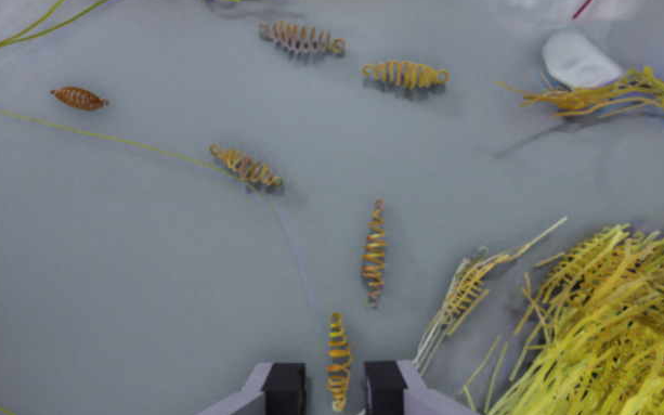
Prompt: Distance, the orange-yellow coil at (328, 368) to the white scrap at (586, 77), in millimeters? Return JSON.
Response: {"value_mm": 138}

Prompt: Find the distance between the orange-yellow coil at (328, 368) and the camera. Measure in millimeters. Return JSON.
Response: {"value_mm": 86}

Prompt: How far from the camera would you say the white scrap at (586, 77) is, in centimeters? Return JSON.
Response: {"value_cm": 10}

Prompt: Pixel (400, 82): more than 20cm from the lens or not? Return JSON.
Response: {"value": false}

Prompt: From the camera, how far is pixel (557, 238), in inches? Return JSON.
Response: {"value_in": 4}

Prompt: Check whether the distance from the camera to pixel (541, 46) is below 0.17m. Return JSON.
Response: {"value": true}

